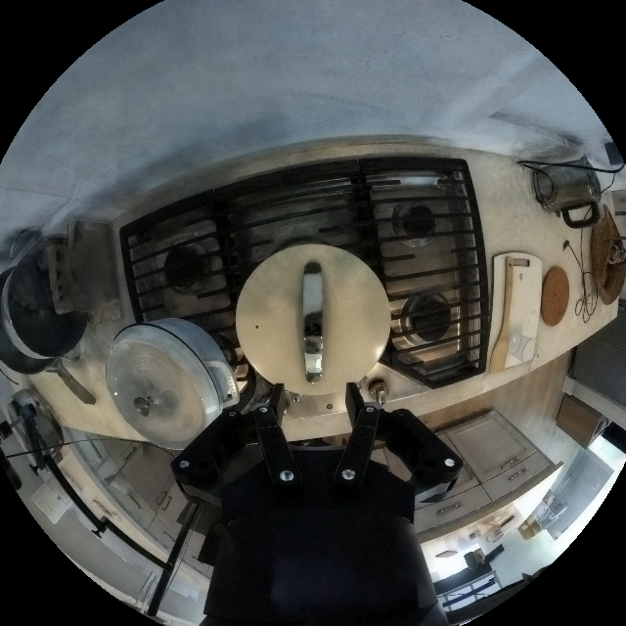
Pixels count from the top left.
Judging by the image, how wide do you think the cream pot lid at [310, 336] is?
Roughly 199 millimeters.
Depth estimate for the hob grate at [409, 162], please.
I'd say 359 millimeters.
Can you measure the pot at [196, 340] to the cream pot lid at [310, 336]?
Roughly 203 millimeters.
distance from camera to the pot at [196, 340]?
Estimated at 351 millimeters.
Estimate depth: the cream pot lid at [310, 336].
It's 270 millimeters away.
